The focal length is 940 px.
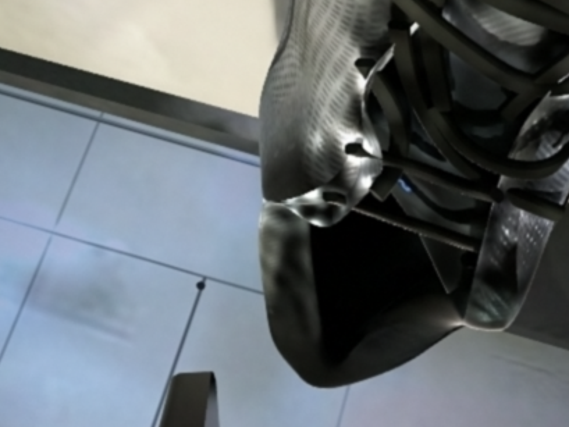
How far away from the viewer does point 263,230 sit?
311 millimetres

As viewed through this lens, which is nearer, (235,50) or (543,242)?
(543,242)

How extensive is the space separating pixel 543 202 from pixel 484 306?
3.3cm

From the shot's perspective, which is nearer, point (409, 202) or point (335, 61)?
point (335, 61)

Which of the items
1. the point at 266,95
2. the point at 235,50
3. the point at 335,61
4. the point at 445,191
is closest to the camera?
the point at 335,61

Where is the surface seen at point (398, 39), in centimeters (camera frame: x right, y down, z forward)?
(2.4, -3.7, 20.3)

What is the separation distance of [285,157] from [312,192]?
0.019 meters

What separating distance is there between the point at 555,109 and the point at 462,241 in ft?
0.162

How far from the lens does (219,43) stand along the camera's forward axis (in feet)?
1.215

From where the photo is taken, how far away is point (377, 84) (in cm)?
21.3

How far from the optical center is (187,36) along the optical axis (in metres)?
0.372

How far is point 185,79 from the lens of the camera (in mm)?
404

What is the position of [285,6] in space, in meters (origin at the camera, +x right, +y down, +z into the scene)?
(0.000, -0.074, 0.335)

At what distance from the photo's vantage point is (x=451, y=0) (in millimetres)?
202

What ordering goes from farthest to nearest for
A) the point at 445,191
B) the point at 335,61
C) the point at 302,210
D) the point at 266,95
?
the point at 266,95 → the point at 302,210 → the point at 445,191 → the point at 335,61

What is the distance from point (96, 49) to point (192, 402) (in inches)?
11.23

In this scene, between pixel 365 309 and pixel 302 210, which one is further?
pixel 365 309

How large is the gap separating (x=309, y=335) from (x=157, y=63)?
5.58 inches

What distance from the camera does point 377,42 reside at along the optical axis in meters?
0.210

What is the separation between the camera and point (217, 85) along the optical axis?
0.401m

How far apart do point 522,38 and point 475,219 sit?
6.2cm

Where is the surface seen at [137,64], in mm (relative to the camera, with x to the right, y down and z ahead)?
(-64, -65, 404)

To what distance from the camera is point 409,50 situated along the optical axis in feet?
0.672
